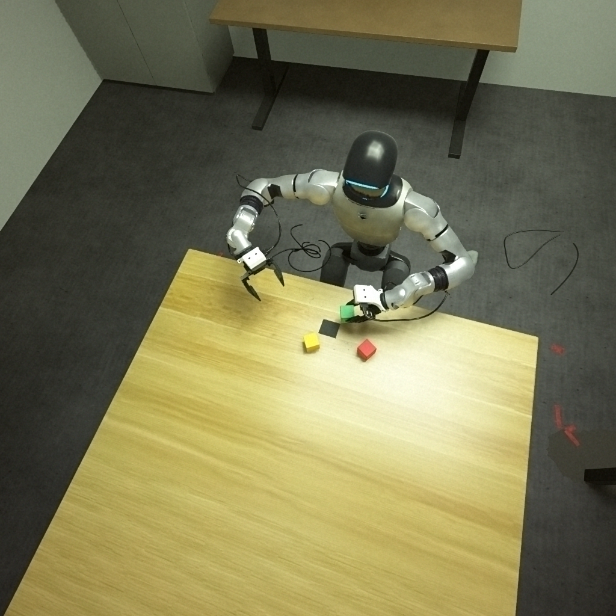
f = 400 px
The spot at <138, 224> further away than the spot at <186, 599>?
yes
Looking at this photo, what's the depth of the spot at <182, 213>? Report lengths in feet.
about 8.0 feet
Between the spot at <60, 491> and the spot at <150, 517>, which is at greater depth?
the spot at <60, 491>
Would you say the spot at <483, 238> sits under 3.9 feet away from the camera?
no
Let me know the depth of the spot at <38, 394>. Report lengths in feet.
about 6.7 feet
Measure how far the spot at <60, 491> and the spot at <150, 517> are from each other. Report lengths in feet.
about 3.7 feet
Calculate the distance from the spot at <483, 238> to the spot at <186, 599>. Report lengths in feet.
about 6.9 feet
